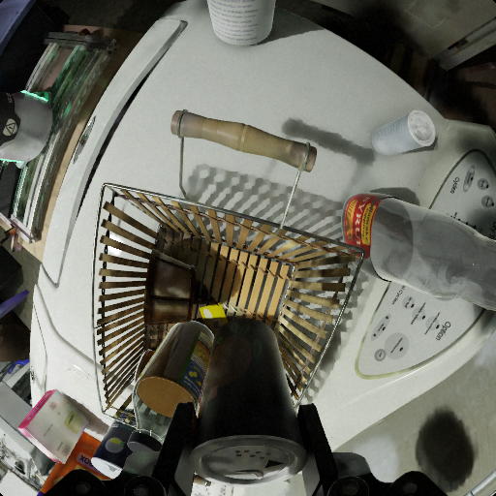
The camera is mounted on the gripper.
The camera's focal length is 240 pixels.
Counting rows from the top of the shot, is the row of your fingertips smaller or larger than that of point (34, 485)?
Smaller.
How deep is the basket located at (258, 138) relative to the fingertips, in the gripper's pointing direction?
0.09m.
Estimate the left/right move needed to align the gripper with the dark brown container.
Left by 0.09m.
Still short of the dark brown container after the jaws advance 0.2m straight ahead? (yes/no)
No.
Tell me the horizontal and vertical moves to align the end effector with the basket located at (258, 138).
Right by 0.01m, up by 0.13m.
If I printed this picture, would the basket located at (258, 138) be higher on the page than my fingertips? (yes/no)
Yes.
